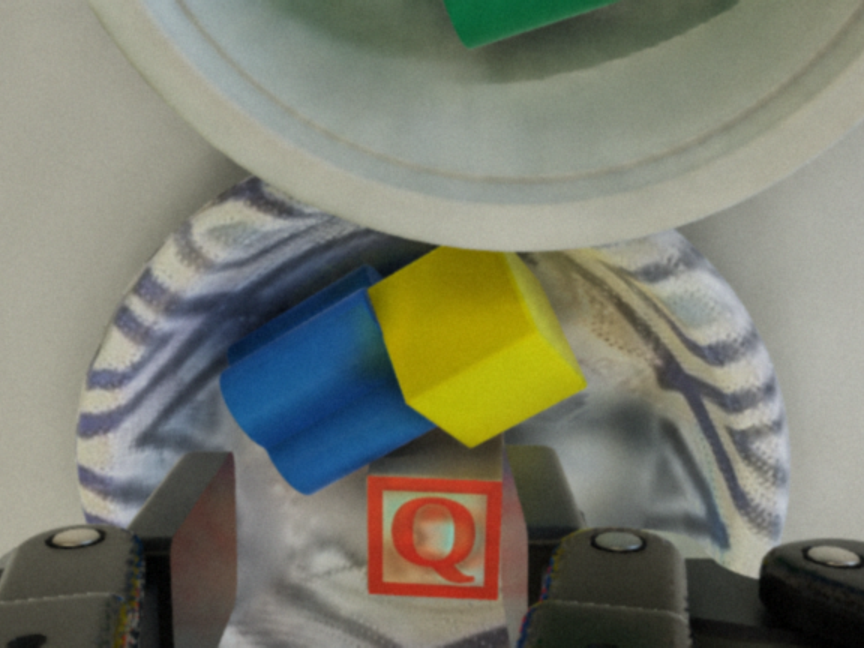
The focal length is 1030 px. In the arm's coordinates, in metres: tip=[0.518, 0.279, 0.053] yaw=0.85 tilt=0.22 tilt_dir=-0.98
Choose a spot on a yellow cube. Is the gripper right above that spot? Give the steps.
Yellow cube: at (468, 330)
Spot straight below the gripper: (405, 342)
Error right in the picture ≈ 0.013 m
Error up in the picture ≈ 0.005 m
Picture right, in the arm's axes = (cos(yaw), sin(yaw)) = (cos(0.85), sin(0.85)) = (0.660, 0.751)
Picture up, in the arm's axes = (-sin(yaw), cos(yaw)) = (-0.751, 0.660)
Move = error right × picture right + error up × picture up = 0.013 × (0.660, 0.751) + 0.005 × (-0.751, 0.660) = (0.005, 0.013) m
New position = tip + move = (0.518, 0.279) + (0.005, 0.013) = (0.523, 0.292) m
Distance to move = √(0.005² + 0.013²) = 0.014 m
Lined up (within 0.02 m)? 0.014 < 0.02, so yes
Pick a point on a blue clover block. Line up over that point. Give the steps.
Blue clover block: at (318, 371)
Spot straight below the gripper: (405, 342)
Error right in the picture ≈ -0.018 m
Error up in the picture ≈ -0.008 m
Picture right, in the arm's axes = (cos(yaw), sin(yaw)) = (cos(0.85), sin(0.85)) = (0.660, 0.751)
Picture up, in the arm's axes = (-sin(yaw), cos(yaw)) = (-0.751, 0.660)
Move = error right × picture right + error up × picture up = -0.018 × (0.660, 0.751) + (-0.008) × (-0.751, 0.660) = (-0.006, -0.019) m
New position = tip + move = (0.518, 0.279) + (-0.006, -0.019) = (0.512, 0.260) m
Distance to move = √((-0.006)² + (-0.019)²) = 0.01992 m
Lined up before moving (within 0.02 m)? 0.01992 < 0.02, so yes
